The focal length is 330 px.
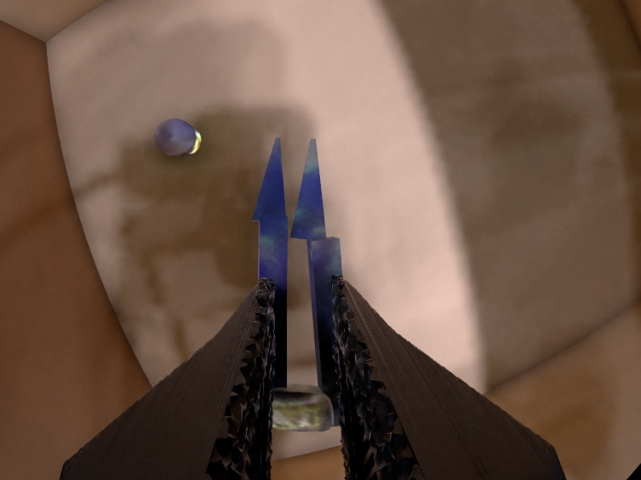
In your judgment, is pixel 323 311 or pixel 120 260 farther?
pixel 120 260

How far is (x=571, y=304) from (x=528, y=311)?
35mm

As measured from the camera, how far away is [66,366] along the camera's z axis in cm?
9.8

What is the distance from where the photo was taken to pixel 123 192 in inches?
5.38

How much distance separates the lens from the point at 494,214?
0.146 meters

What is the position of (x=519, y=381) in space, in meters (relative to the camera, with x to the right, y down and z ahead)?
(0.115, 0.080, 0.156)

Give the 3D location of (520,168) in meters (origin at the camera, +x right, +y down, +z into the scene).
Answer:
(0.099, -0.036, 0.143)

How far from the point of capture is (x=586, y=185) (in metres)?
0.146

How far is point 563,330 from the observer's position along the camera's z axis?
0.158m

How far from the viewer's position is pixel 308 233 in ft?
0.327

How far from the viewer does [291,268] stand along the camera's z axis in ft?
0.476

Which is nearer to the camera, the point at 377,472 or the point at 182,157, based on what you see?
the point at 377,472

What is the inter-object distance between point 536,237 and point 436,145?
73 millimetres

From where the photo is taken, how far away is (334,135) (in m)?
0.138

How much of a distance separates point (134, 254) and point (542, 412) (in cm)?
21.6

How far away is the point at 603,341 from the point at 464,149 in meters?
0.151

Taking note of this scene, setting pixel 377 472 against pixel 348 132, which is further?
pixel 348 132
